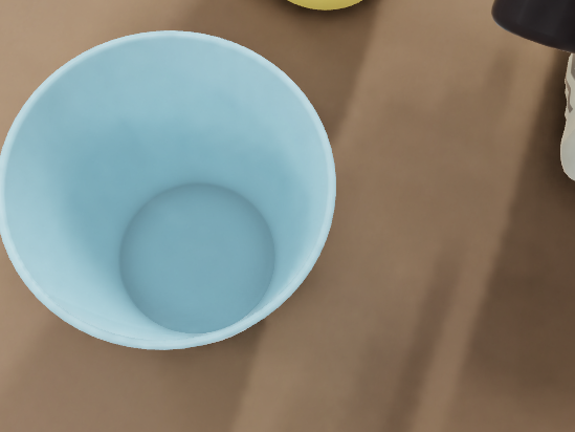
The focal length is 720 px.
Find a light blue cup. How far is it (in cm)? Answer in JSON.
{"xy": [166, 219], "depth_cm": 23.7}
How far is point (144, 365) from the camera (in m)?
0.226
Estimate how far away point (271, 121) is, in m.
0.186
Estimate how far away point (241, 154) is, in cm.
21.6
